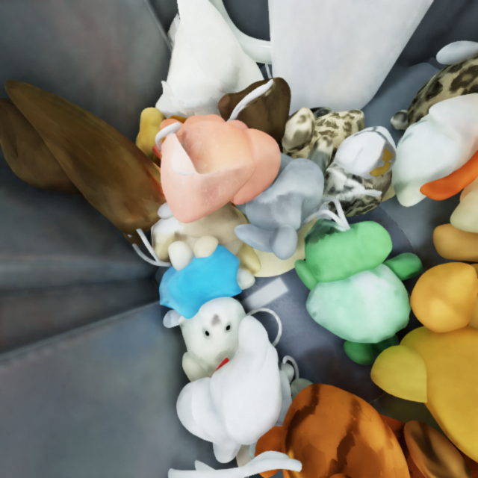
The coral plush toy at <206, 150> — how wide is it in reality?
About 4.3 cm across.

